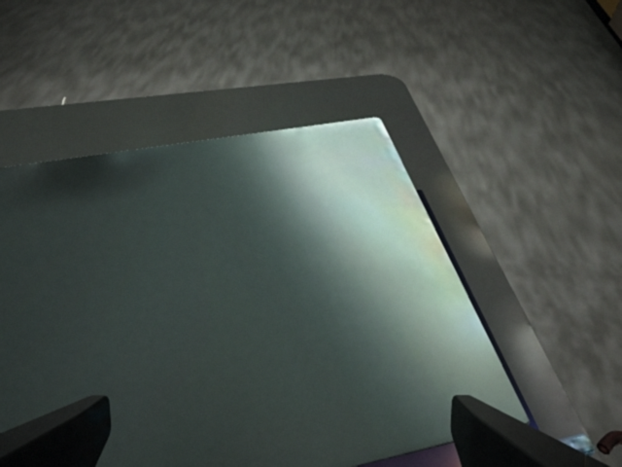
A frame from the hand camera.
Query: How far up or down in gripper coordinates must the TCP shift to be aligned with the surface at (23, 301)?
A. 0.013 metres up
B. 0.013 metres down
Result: B.
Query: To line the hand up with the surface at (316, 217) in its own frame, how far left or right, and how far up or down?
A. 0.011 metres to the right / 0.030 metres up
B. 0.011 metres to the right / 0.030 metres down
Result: A.
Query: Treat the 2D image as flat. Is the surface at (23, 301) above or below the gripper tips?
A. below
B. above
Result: B.
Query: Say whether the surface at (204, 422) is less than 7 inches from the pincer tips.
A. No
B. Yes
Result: B.
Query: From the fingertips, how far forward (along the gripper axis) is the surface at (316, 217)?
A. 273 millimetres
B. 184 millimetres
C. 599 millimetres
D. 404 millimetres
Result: B.
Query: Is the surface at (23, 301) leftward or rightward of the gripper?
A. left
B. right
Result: A.
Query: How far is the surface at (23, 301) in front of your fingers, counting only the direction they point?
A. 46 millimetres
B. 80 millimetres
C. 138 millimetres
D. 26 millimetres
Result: C.
